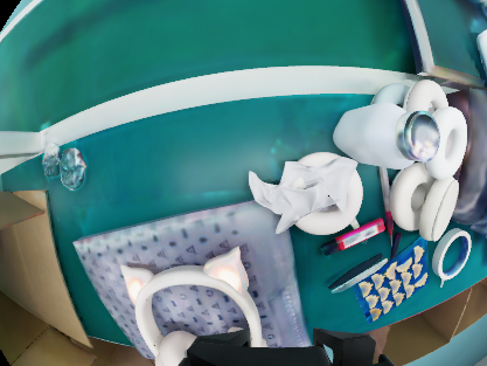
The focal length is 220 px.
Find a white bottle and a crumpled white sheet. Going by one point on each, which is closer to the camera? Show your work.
White bottle: pixel (357, 132), depth ~ 19.0 cm
Crumpled white sheet: pixel (338, 184), depth ~ 23.1 cm
Compare the depths: 19.0 < 23.1
Answer: white bottle
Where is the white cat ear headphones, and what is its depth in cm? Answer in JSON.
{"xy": [168, 349], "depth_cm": 19.8}
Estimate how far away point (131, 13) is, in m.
0.203
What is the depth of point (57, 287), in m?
0.240
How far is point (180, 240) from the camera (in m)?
0.233
